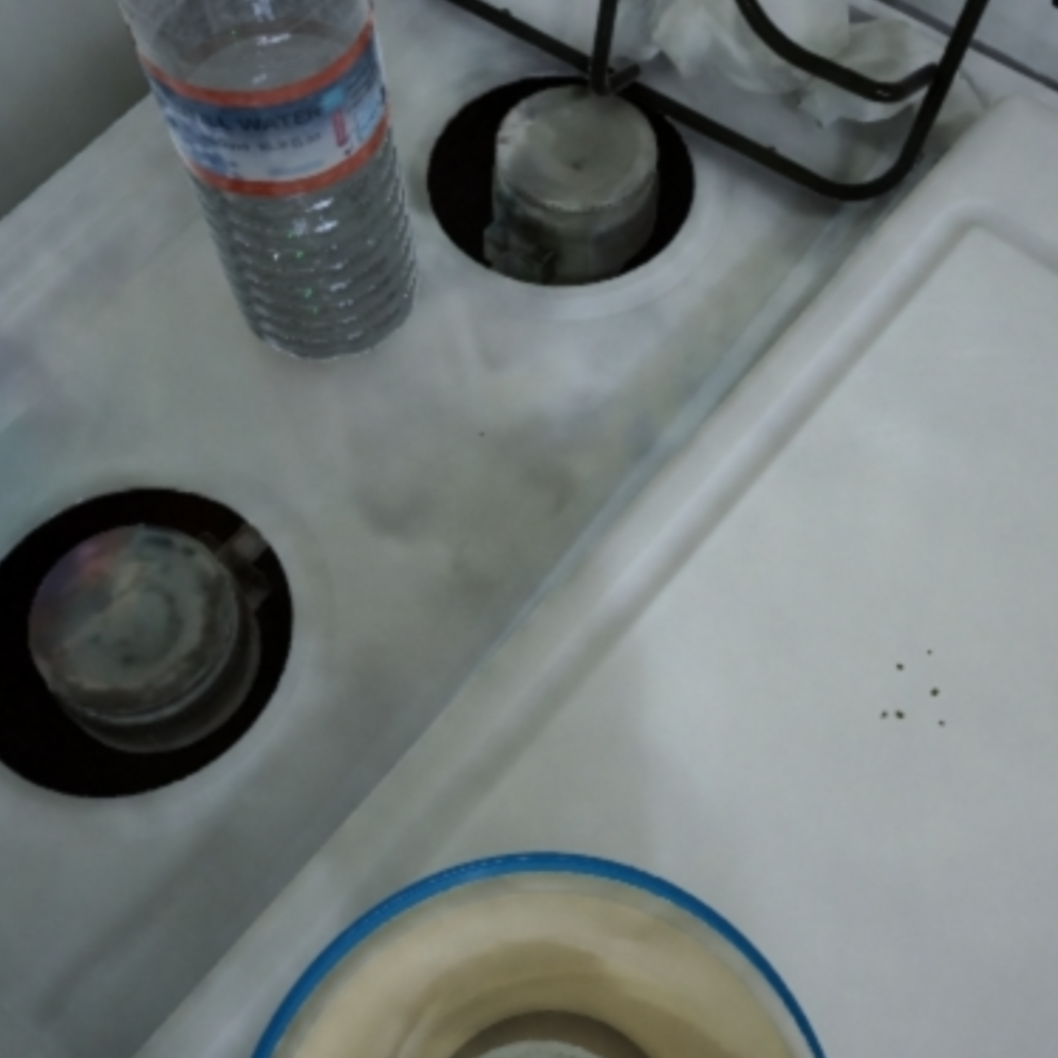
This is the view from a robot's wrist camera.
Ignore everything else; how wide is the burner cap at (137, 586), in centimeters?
6.1 centimeters
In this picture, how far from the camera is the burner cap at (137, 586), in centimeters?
39.4 centimeters
